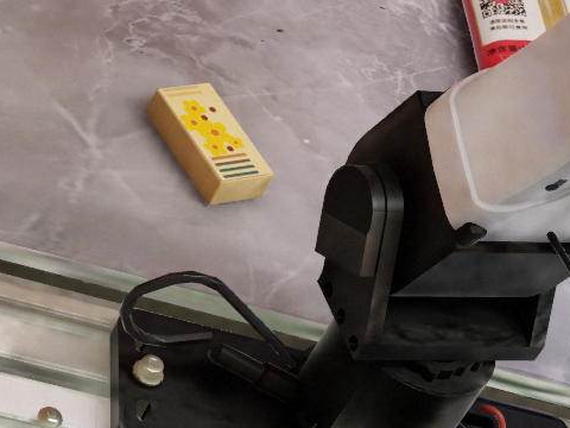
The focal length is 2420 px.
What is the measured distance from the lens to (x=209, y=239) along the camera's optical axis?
1.014 meters

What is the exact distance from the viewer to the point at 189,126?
1.034 m

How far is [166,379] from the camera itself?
931 millimetres

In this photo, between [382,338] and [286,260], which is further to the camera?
[286,260]

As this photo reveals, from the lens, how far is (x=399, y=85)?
45.13 inches

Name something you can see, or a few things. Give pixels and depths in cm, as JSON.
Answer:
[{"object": "yellow patterned small block", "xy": [183, 125], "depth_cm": 103.3}]

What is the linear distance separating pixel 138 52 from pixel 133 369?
0.207 m

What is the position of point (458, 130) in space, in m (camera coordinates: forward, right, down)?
(0.848, 0.061, -0.029)

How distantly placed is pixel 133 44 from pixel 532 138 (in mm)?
309

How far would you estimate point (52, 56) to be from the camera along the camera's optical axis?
1.058 metres

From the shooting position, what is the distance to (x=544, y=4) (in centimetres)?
118.8

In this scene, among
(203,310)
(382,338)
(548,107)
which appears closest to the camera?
(548,107)

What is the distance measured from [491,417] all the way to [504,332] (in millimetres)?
85

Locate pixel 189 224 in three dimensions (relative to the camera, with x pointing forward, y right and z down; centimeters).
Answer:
(101.6, -4.0, 0.4)

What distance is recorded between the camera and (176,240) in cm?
100.6

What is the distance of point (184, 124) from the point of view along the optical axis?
103.4cm

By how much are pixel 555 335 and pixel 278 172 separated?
14.1 centimetres

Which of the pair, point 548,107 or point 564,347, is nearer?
point 548,107
